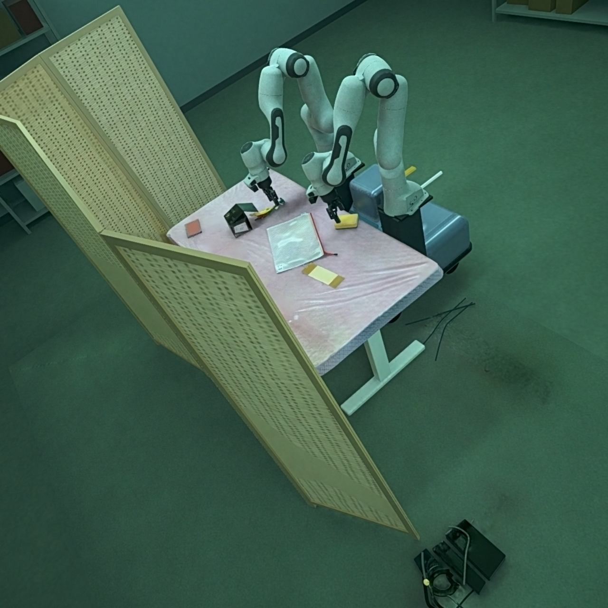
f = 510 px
[request] Nearer to camera: the black case located at (488, 554), or the mesh pouch located at (296, 231)?
[reply] black case
[request] Which has the larger distance to the camera, point (293, 280) or point (239, 198)?
[reply] point (239, 198)
[request] Tell me the distance from the viewpoint to point (370, 249). Answer in feet. Just the number.
[reply] 7.5
[request] Depth reading at the black rectangular box located at (451, 558), in feet? Just the number.
[reply] 6.6
[request] If I'm looking through this camera, how far away is point (236, 223), in feet? Just the number.
[reply] 8.4
[request] please estimate depth for point (319, 84)
Answer in feet. Just the number.
[reply] 7.7
[request] How far is point (313, 61) from where the picture was taken, in feet? Just the number.
[reply] 7.5
[request] Depth reading at point (321, 321), in feet? Just the number.
[reply] 6.8
